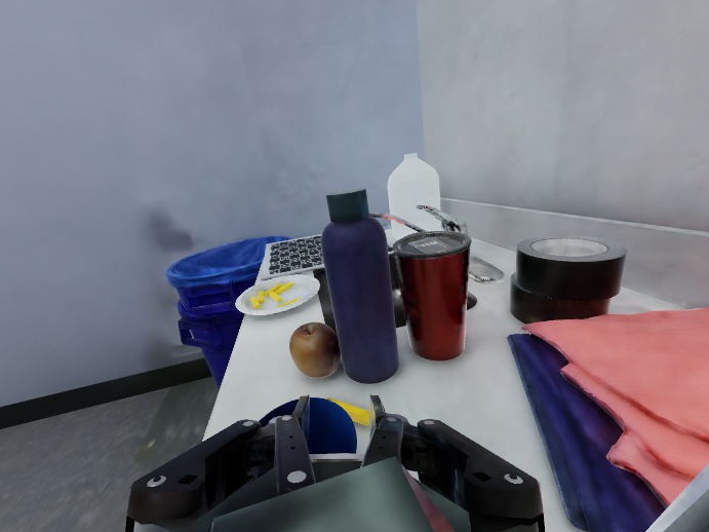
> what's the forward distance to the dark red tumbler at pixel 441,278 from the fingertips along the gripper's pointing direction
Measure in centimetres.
around 9.6 centimetres
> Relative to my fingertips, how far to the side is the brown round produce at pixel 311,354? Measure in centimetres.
3.6 centimetres to the left
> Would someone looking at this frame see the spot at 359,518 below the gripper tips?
yes
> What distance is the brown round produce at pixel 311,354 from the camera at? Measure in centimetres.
around 32.7 centimetres
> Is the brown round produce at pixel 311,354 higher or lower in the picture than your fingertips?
higher
